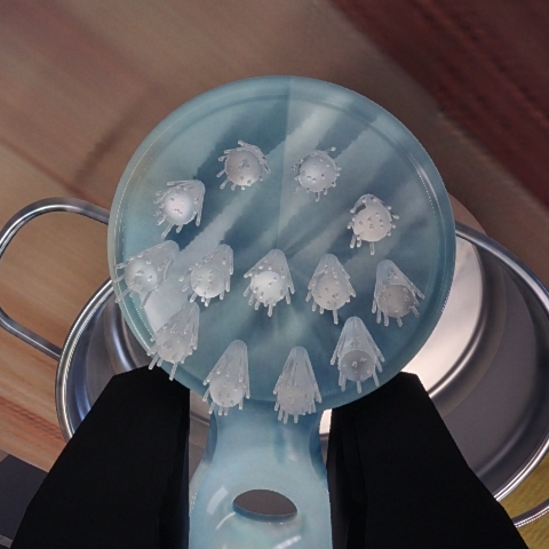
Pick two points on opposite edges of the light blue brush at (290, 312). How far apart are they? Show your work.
Actual size: about 3.8 cm
Endpoints: (121, 312), (442, 312)
Size in the image = 442 - 121 = 321 px
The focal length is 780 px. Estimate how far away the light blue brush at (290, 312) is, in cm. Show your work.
Depth = focal length * actual size / size in the image = 780 * 3.8 / 321 = 9.2 cm
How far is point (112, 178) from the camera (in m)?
0.152
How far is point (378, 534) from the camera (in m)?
0.082
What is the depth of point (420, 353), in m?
0.179
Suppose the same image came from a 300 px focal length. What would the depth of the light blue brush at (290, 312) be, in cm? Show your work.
Depth = focal length * actual size / size in the image = 300 * 3.8 / 321 = 3.6 cm
